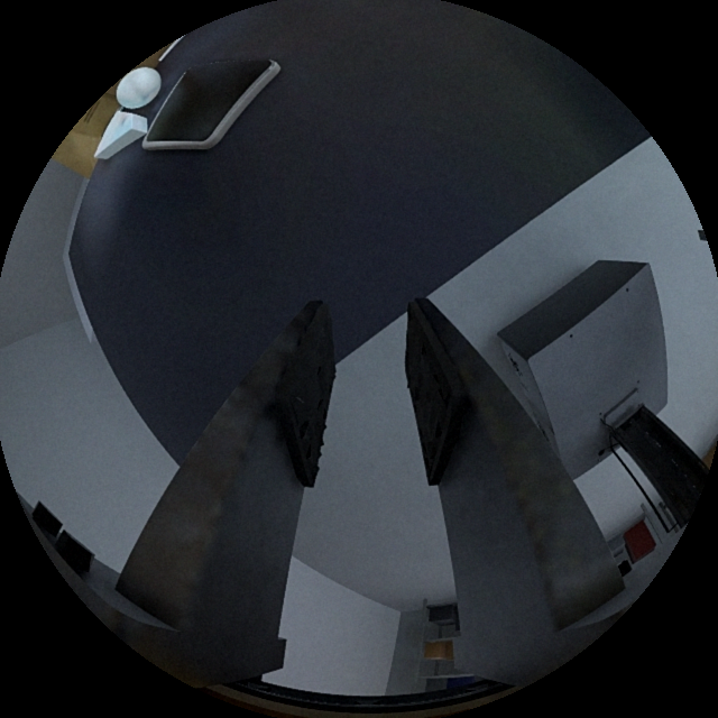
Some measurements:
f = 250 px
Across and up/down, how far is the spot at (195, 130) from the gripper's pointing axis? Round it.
To line the gripper up with the spot at (195, 130) in its own frame, it should move 15 centimetres left and 15 centimetres up.
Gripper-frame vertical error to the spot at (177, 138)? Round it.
The up/down offset of the spot at (177, 138) from the tool axis, in the gripper frame, is 15 centimetres up.
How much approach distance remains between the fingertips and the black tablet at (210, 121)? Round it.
Moving straight along its axis, the tool tip reaches the level of the black tablet after 13 centimetres.
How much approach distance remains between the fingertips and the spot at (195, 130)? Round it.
Moving straight along its axis, the tool tip reaches the level of the spot at (195, 130) after 13 centimetres.
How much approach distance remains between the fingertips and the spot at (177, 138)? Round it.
Moving straight along its axis, the tool tip reaches the level of the spot at (177, 138) after 14 centimetres.
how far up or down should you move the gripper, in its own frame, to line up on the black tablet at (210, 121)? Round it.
The up/down move of the end effector in its own frame that lines it up with the black tablet at (210, 121) is 15 centimetres up.
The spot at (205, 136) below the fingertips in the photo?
No.
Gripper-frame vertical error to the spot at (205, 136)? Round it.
The gripper's vertical error to the spot at (205, 136), expressed in its own frame, is 13 centimetres up.
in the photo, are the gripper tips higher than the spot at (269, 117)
No.
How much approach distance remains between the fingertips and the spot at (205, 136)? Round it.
Moving straight along its axis, the tool tip reaches the level of the spot at (205, 136) after 13 centimetres.
